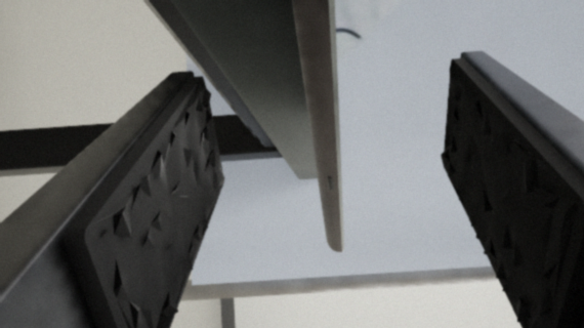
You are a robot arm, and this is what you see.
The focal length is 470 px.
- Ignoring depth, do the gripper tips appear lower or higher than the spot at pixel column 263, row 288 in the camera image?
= higher
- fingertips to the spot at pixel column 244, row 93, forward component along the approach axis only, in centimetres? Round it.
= 8
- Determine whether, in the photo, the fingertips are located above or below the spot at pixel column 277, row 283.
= above
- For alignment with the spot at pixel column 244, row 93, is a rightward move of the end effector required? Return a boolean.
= false
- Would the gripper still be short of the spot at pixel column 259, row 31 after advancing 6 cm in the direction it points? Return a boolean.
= false
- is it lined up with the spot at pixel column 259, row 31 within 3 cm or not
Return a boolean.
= true
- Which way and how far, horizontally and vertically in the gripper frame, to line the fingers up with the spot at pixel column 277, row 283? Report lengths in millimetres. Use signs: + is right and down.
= -49, 283
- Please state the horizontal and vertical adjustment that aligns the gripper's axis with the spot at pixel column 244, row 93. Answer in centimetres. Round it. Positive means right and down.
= -3, 2
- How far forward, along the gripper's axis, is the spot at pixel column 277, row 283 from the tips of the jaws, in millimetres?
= 284
